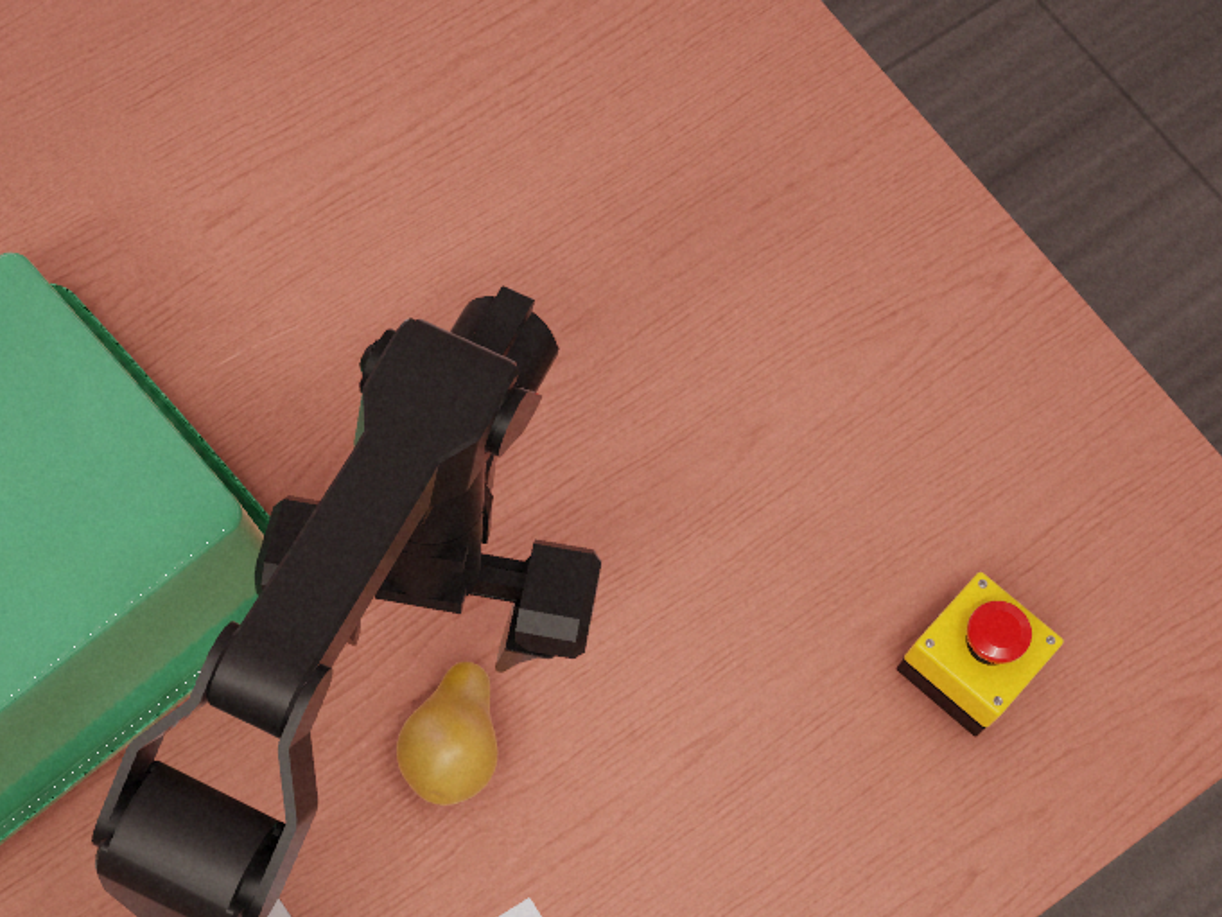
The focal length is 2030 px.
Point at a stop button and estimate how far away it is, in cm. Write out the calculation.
Pixel: (987, 634)
Opposite edges: (936, 704), (1021, 604)
Span in the image = sqrt((1021 - 936)^2 + (704 - 604)^2) = 131 px
Real span: about 8.5 cm
Depth = focal length * real span / span in the image = 2030 * 8.5 / 131 = 131.7 cm
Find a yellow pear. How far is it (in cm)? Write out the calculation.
Pixel: (435, 765)
Opposite edges: (400, 733), (495, 733)
Span in the image = 495 - 400 = 95 px
Real span: about 5.9 cm
Depth = focal length * real span / span in the image = 2030 * 5.9 / 95 = 126.1 cm
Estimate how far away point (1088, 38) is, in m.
2.365
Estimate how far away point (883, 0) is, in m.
2.377
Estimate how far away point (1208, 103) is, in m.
2.338
